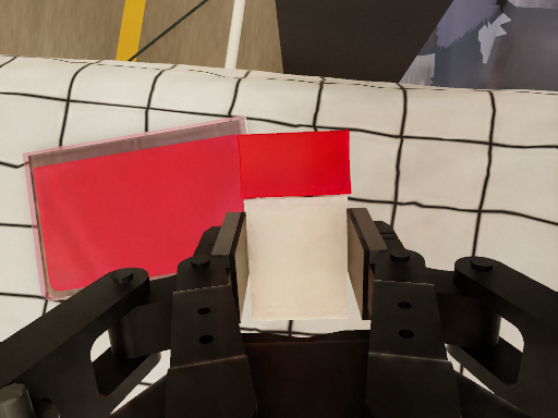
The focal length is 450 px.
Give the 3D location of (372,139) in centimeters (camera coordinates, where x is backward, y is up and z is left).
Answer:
(-24.8, 3.8, -5.1)

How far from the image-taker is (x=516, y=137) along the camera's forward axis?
0.24 meters

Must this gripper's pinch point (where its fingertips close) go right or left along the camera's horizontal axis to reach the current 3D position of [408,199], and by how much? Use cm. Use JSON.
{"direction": "right", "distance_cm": 6.2}

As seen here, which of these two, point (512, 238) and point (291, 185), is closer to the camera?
point (291, 185)

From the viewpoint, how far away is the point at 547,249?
241 mm

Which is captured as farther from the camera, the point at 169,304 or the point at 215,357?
the point at 169,304

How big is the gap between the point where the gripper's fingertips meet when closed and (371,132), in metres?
0.12

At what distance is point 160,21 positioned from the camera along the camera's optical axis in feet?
3.37

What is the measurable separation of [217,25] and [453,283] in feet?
3.37

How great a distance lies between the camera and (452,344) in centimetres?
11.0

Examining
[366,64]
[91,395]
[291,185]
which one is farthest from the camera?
[366,64]

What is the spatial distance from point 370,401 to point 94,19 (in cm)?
116.6

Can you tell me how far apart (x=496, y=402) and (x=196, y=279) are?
67mm

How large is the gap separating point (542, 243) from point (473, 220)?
0.04 metres

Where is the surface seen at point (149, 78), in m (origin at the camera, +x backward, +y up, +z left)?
(-0.259, 0.075, 0.074)

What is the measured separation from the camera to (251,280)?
155 mm

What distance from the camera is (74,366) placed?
90 mm

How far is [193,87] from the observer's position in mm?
256

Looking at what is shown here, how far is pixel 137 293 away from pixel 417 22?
0.37 m

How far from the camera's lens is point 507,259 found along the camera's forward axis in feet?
0.79

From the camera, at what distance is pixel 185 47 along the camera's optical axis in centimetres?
102.2

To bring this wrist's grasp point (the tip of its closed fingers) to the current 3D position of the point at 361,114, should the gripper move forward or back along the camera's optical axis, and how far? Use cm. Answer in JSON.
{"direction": "forward", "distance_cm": 9.3}

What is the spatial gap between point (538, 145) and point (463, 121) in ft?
0.14

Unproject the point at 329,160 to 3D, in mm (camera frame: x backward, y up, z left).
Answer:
(-150, 16, -17)

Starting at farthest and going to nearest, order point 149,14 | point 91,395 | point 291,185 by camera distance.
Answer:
1. point 149,14
2. point 291,185
3. point 91,395

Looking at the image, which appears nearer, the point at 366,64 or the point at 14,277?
the point at 14,277

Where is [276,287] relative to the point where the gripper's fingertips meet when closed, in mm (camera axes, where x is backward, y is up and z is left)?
(-1, -16, 7)
